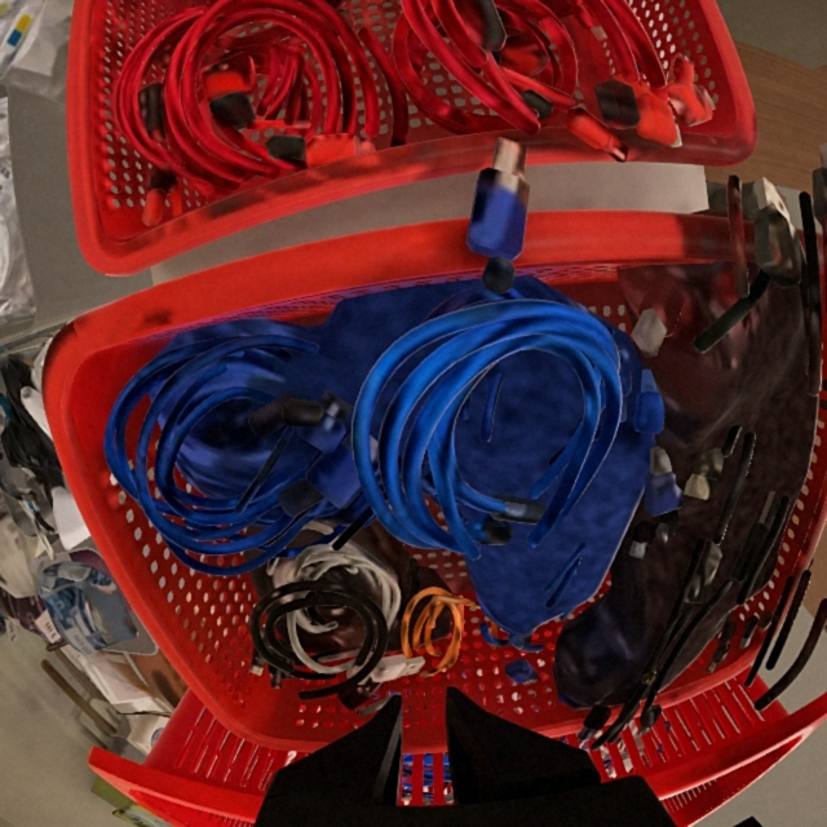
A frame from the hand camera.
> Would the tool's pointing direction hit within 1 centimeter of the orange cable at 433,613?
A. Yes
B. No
B.
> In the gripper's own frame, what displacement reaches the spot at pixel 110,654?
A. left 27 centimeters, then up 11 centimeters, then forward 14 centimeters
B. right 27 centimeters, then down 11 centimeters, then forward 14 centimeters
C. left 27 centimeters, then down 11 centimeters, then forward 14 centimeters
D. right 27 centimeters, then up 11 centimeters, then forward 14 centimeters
C.
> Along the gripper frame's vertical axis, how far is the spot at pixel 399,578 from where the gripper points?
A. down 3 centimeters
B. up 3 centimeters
B.
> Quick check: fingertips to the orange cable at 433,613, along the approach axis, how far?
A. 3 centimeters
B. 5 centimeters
A.
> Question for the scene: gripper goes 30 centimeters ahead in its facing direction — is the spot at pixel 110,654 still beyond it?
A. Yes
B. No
B.
